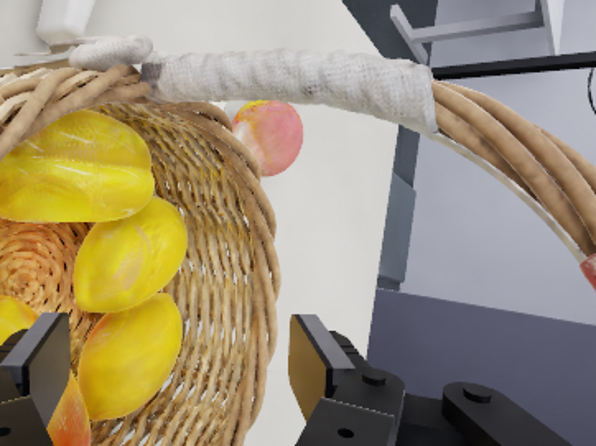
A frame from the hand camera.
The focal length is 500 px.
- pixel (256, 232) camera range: 25.5 centimetres.
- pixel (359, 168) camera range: 64.7 centimetres.
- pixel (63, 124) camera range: 19.3 centimetres.
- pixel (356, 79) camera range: 14.0 centimetres.
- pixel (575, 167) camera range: 12.6 centimetres.
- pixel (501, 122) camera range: 13.1 centimetres.
